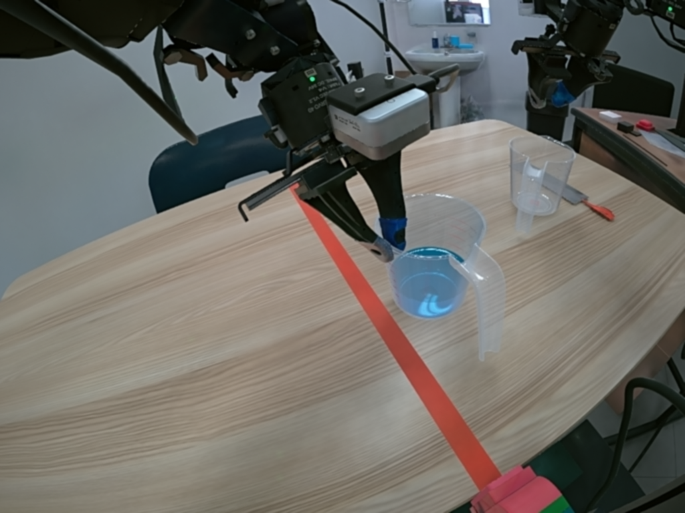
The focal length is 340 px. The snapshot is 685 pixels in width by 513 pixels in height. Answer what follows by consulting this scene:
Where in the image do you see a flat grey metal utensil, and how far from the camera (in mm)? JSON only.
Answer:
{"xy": [571, 197], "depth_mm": 436}

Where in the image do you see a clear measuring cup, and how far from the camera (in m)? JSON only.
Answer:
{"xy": [451, 237], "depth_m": 0.325}

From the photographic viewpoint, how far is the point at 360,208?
0.49 m

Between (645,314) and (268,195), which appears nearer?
(268,195)

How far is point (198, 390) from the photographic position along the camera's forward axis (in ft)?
0.93

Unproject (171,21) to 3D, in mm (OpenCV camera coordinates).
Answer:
(-83, -114, 125)

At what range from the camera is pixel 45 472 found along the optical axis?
20.4cm

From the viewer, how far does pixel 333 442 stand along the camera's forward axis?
234 millimetres

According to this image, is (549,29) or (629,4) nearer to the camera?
(629,4)

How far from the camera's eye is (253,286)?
388 millimetres

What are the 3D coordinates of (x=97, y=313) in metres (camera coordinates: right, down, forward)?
(-0.337, 0.079, 0.387)

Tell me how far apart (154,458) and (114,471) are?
4.7cm

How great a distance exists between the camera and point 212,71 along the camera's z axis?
1145 mm

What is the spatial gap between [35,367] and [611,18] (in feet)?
2.52

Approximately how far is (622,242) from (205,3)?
49.8 centimetres

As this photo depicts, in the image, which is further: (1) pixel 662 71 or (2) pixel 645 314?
(1) pixel 662 71

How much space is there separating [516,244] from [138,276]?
1.671 feet

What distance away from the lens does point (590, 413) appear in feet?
2.68

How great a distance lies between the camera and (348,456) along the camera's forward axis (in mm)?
224
